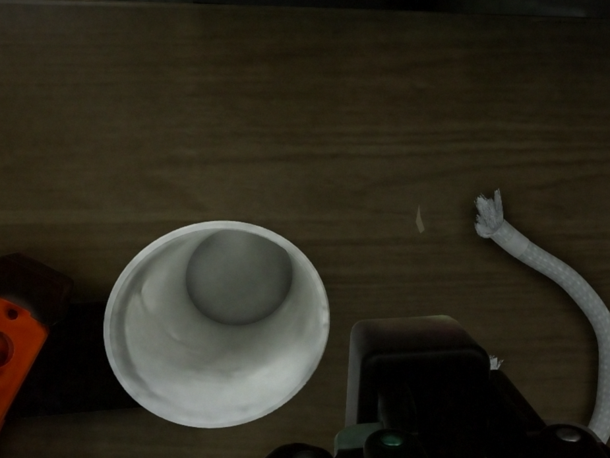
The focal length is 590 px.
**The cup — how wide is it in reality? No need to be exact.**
9 cm

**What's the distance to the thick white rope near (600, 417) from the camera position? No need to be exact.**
36 cm

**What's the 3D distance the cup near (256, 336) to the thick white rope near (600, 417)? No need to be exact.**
22 cm

